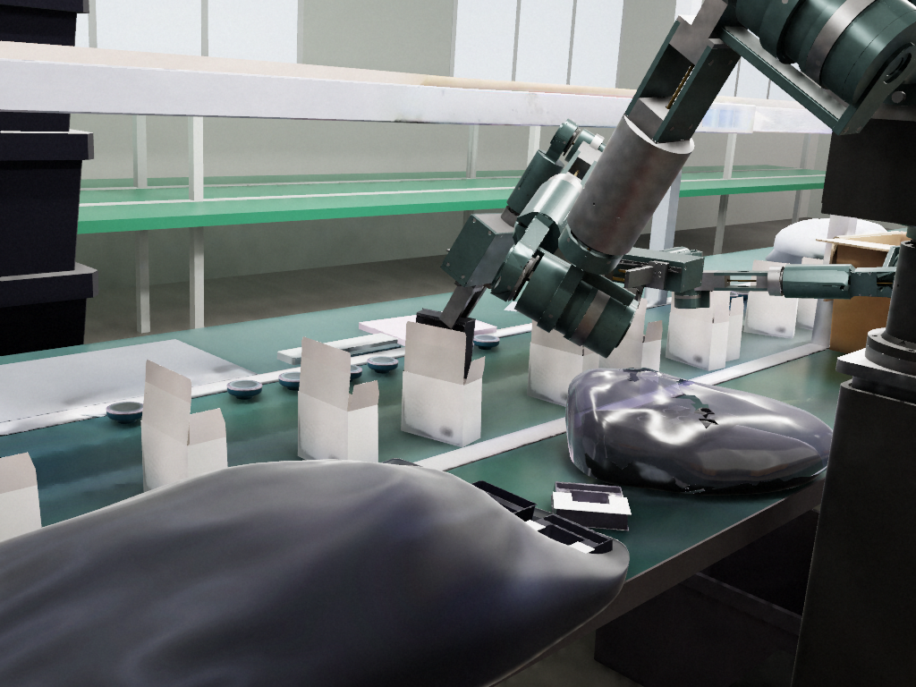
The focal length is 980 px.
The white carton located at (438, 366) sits 4 ft from the camera.
